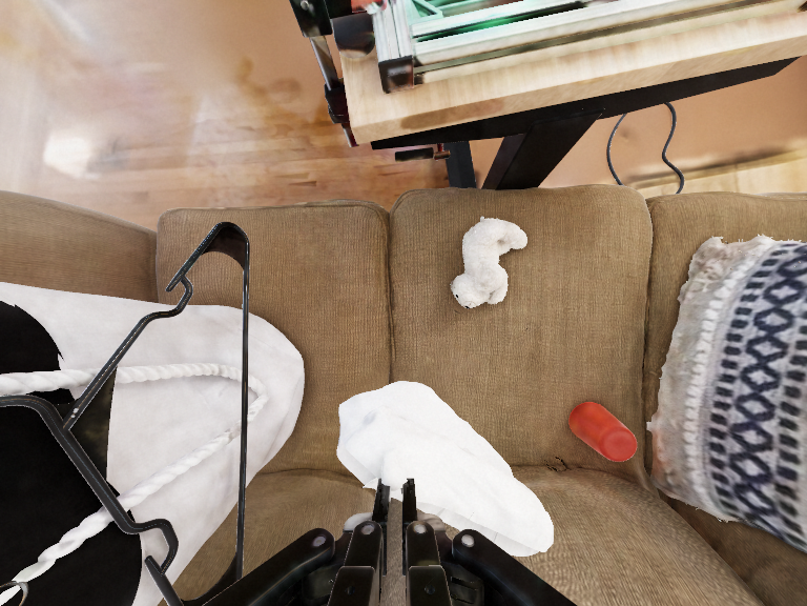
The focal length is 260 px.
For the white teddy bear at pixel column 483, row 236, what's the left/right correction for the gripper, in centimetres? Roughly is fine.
15 cm to the right

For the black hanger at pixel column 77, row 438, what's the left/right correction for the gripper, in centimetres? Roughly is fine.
23 cm to the left

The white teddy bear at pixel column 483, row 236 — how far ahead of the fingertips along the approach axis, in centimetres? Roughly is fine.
29 cm

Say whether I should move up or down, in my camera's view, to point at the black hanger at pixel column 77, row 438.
up

